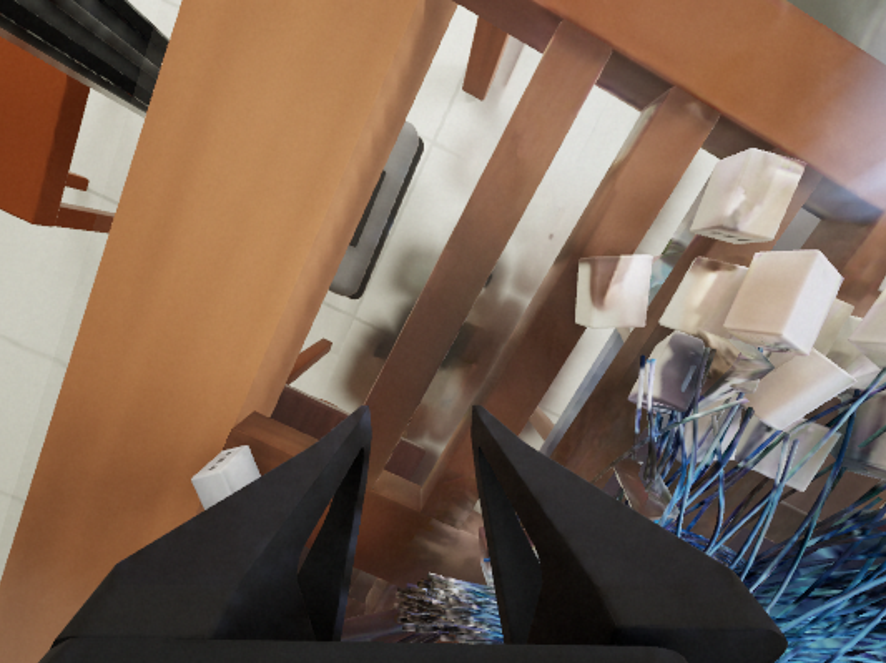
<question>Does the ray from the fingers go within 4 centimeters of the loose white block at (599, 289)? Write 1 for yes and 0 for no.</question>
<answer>0</answer>
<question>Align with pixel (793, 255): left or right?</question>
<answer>right</answer>
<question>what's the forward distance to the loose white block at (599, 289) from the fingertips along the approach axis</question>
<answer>about 4.5 centimeters</answer>
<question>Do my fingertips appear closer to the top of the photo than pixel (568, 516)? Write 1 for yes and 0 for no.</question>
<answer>1</answer>
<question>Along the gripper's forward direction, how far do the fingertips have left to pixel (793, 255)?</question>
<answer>about 2.5 centimeters</answer>
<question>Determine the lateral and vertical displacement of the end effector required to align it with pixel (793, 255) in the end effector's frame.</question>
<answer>right: 13.3 centimeters, up: 5.5 centimeters</answer>
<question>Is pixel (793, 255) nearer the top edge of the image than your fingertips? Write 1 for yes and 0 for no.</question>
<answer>1</answer>
